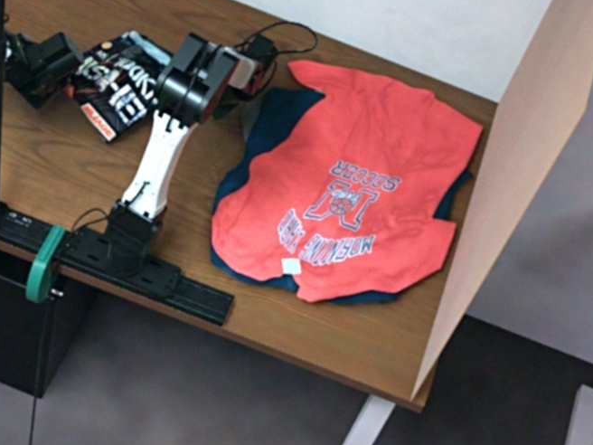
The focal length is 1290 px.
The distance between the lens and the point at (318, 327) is 235cm.
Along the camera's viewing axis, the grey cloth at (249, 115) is 261cm out.
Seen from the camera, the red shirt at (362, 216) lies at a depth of 248cm.
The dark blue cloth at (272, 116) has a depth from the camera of 261cm.
